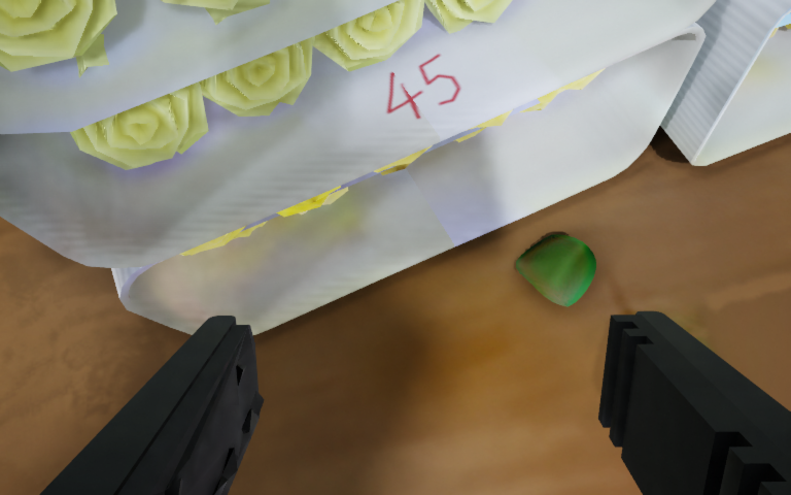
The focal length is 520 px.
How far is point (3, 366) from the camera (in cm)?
20.4
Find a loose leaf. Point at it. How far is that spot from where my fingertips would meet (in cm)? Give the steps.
Where the fingertips would meet: at (434, 367), depth ≈ 7.2 cm
Loose leaf: at (558, 282), depth ≈ 20.5 cm
Forward = object depth - fingertip depth = 20.5 - 7.2 = 13.3 cm
Right of the fingertips ≈ 5.9 cm
Down from the fingertips ≈ -0.3 cm
Total distance = √(forward² + right² + down²) = √(13.3² + 5.9² + (-0.3)²) = 14.6 cm
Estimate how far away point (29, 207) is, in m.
0.11
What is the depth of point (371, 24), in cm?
14.1
